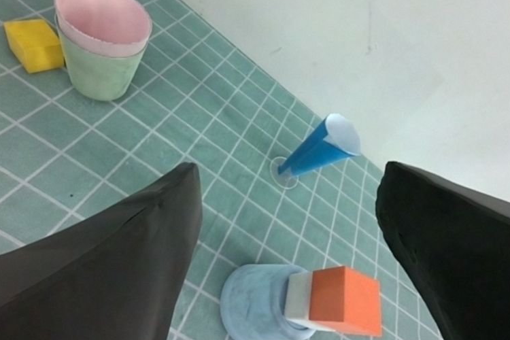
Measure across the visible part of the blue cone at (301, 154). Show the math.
Physical span ≈ 13.2 cm
Edge pixels: (269, 170), (356, 129)
Span in pixels = √((356 - 269)² + (170 - 129)²) = 96 px
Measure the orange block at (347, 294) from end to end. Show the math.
Physical span ≈ 4.9 cm
Edge pixels: (344, 333), (350, 268)
Span in pixels = √((350 - 344)² + (333 - 268)²) = 65 px
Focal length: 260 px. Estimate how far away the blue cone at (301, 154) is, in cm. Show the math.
Distance from the camera = focal length × physical span / span in pixels = 260 × 13.2 / 96 = 35.8 cm
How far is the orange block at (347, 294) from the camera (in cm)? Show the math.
Distance from the camera = focal length × physical span / span in pixels = 260 × 4.9 / 65 = 19.6 cm
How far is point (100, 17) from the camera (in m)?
0.274
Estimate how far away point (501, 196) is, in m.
0.475
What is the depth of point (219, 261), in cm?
28.9
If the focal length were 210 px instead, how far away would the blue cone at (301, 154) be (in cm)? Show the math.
Distance from the camera = focal length × physical span / span in pixels = 210 × 13.2 / 96 = 28.9 cm
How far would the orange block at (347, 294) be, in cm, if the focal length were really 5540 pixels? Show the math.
Distance from the camera = focal length × physical span / span in pixels = 5540 × 4.9 / 65 = 417.6 cm
